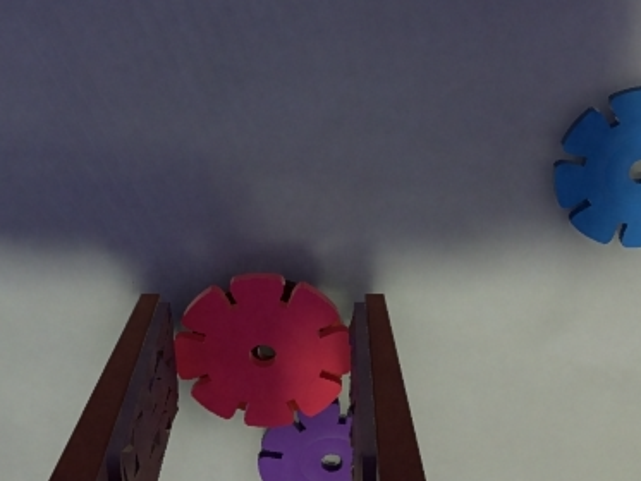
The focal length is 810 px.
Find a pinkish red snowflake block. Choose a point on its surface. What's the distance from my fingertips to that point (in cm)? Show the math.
Where the fingertips would meet: at (264, 350), depth: about 15.1 cm
Pinkish red snowflake block: at (260, 394), depth: about 15.3 cm
Forward = object depth - fingertip depth = 15.3 - 15.1 = 0.2 cm
Right of the fingertips: about -0.1 cm
Down from the fingertips: about 0.9 cm
Total distance = sqrt(forward^2 + right^2 + down^2) = sqrt(0.2^2 + (-0.1)^2 + 0.9^2) = 0.9 cm
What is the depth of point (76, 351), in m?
0.171
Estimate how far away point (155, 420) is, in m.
0.133
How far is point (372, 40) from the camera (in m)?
0.146
